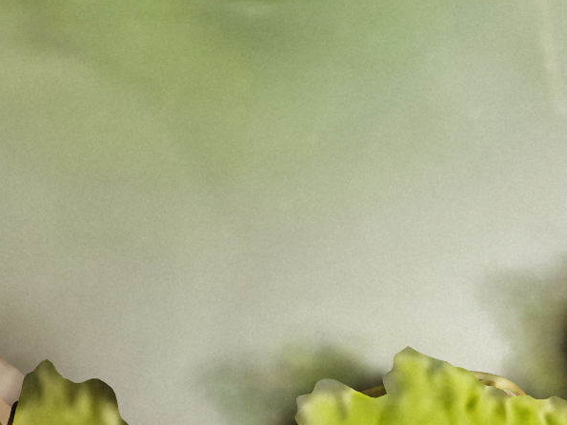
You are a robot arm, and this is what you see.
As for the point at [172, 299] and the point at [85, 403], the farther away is the point at [172, 299].
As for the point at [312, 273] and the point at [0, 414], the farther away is the point at [312, 273].
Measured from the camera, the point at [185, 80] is 30 centimetres away.
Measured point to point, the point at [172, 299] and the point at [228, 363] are 3 centimetres apart.
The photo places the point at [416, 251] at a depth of 28 centimetres.
